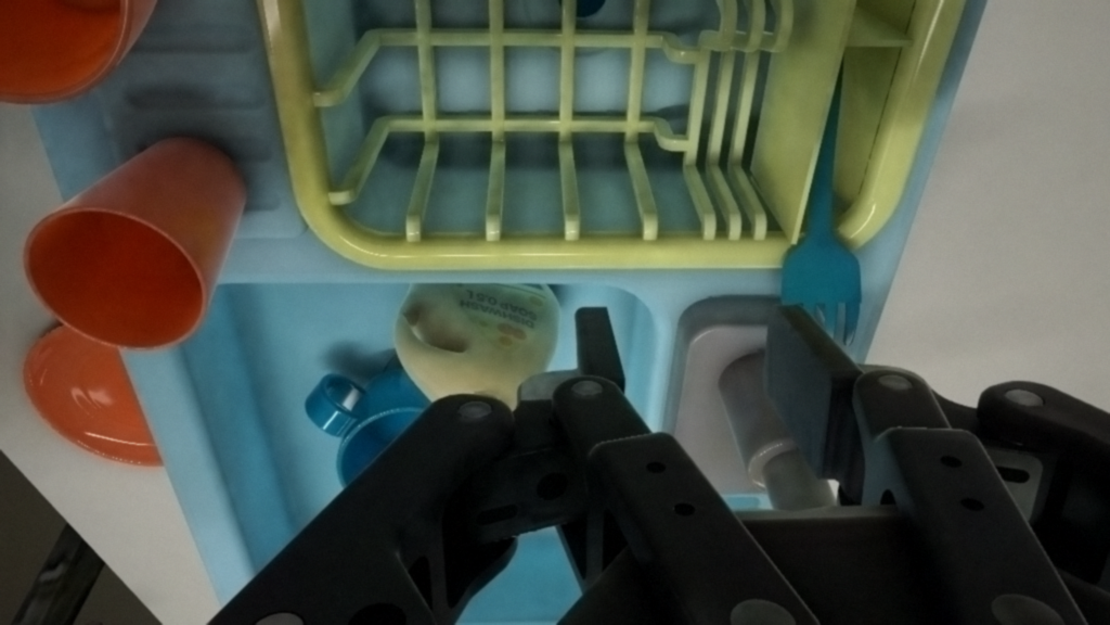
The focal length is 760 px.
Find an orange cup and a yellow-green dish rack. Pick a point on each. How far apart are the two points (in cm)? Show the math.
Orange cup: at (159, 258), depth ~ 21.8 cm
Yellow-green dish rack: at (886, 127), depth ~ 22.2 cm
Difference in the image plane ~ 21.3 cm
Depth difference = 22.2 - 21.8 = 0.4 cm
Distance = sqrt(difference in the image plane**2 + depth difference**2) = sqrt(21.3**2 + 0.4**2) = 21.3 cm
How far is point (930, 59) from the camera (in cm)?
20.7
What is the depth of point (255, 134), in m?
0.218
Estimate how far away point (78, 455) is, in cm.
42.7
